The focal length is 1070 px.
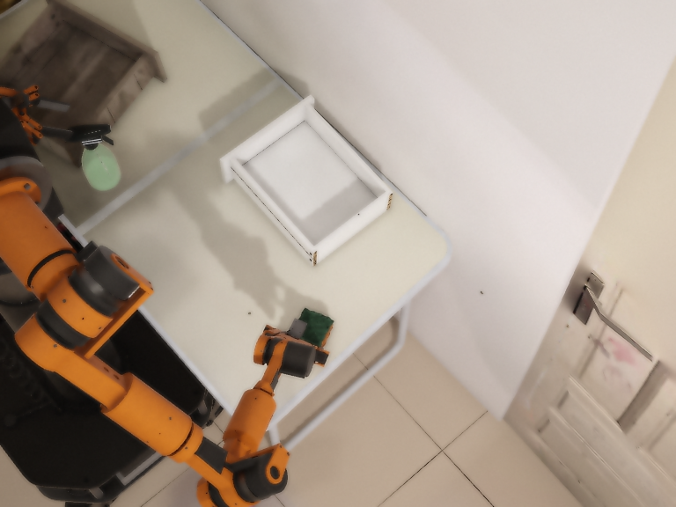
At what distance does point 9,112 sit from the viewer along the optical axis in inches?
56.68

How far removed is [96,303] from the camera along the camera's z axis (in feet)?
4.55

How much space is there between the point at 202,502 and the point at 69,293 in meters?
0.42

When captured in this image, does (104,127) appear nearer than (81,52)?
Yes

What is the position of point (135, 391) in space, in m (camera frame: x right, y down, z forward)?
(-0.276, 0.188, 1.465)

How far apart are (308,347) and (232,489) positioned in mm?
344

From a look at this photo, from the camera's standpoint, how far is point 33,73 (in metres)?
2.50

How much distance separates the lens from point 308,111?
7.779 feet

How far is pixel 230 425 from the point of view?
1.70m

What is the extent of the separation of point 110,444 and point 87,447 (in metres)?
0.05

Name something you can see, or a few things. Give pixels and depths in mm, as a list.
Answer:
- white box (280, 162): 2383 mm
- green spray bottle (102, 164): 2304 mm

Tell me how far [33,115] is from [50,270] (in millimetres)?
1152

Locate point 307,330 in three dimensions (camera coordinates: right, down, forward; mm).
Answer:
(-62, 158, 2203)

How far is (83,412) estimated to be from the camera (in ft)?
8.06

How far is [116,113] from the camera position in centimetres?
243.6

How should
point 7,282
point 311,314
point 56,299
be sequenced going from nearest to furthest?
point 56,299 → point 7,282 → point 311,314

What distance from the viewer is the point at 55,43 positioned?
2.53m

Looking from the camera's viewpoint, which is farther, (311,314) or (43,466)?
(43,466)
